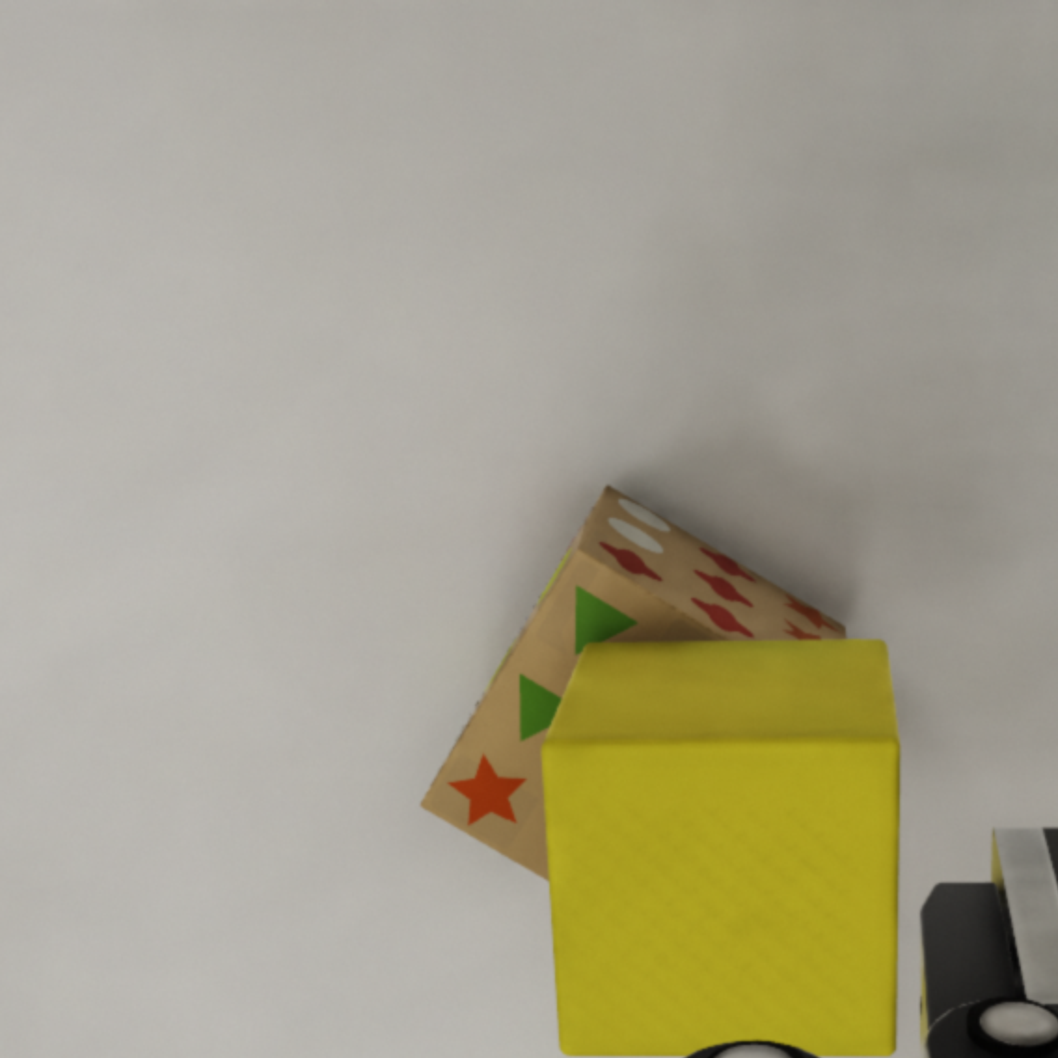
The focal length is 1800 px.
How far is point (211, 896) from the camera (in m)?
0.373
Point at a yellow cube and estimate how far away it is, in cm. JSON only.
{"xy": [762, 772], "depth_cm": 24.7}
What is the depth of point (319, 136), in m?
0.321
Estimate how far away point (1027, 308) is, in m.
0.326
